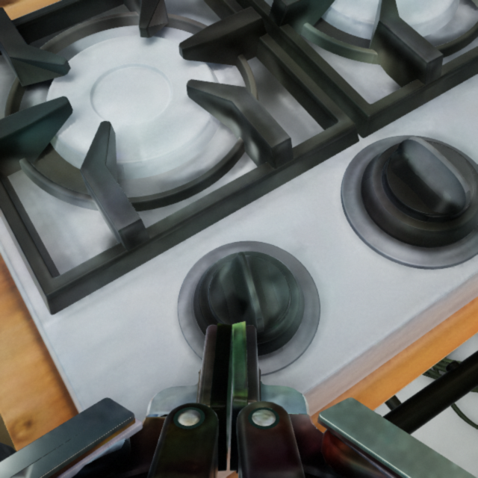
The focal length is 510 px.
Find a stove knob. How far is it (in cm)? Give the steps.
Position in the image: (423, 201)
Edges: (419, 138), (419, 247)
Size in pixels = 247 - 138 = 109 px
Physical size ≈ 3.9 cm
Depth = focal length * physical size / size in pixels = 510 * 3.9 / 109 = 18.2 cm
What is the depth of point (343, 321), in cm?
17.8
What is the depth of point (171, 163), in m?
0.21
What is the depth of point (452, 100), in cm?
22.5
